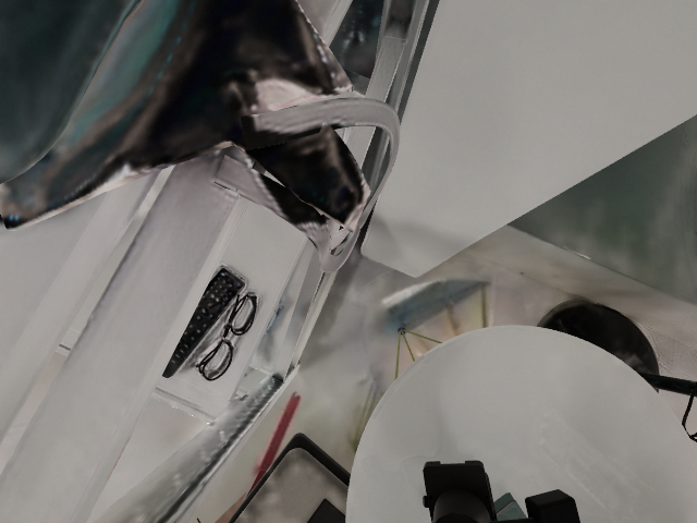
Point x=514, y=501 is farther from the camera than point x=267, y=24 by 28.7 cm.
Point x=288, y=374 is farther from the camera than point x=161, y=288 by 75.4 cm.
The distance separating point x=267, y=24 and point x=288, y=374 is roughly 85.2 cm.
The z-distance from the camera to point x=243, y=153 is 14.3 cm.
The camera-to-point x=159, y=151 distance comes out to 13.4 cm.
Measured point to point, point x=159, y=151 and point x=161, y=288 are 5.4 cm apart.
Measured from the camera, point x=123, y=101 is 13.4 cm away.
